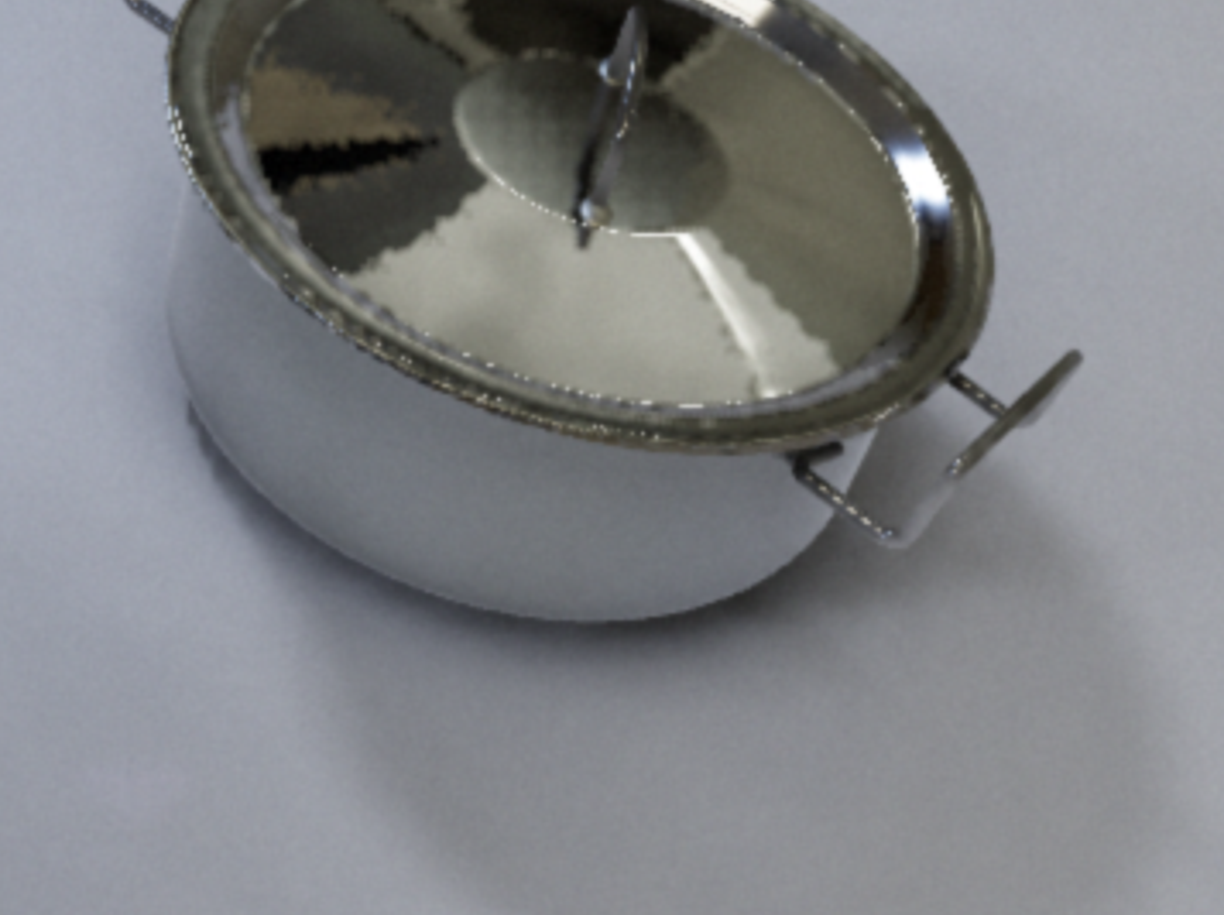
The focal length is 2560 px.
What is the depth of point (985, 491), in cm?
33.8
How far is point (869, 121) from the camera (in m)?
0.325
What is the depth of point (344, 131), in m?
0.292
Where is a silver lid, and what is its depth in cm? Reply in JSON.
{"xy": [416, 66], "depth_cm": 30.3}
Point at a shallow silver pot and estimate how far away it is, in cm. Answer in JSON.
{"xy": [437, 526], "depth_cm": 28.3}
